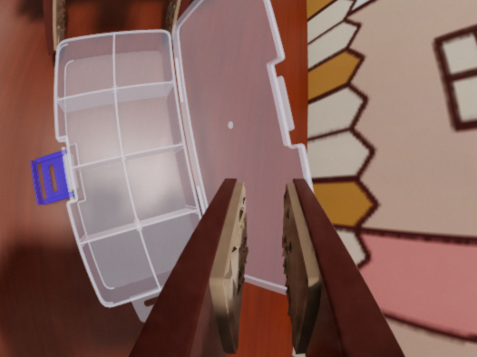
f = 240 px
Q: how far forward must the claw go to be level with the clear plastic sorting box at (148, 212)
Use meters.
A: 0.044 meters
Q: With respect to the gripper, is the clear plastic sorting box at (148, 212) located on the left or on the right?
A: left
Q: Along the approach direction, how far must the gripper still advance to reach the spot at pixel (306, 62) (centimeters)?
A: 15.8 centimeters
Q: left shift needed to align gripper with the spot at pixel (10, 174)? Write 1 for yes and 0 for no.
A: 1
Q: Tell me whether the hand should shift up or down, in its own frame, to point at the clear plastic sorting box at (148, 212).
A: down
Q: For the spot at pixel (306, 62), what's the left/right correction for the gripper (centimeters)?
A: right: 3.7 centimeters
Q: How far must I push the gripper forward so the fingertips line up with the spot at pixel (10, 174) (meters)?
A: 0.010 meters
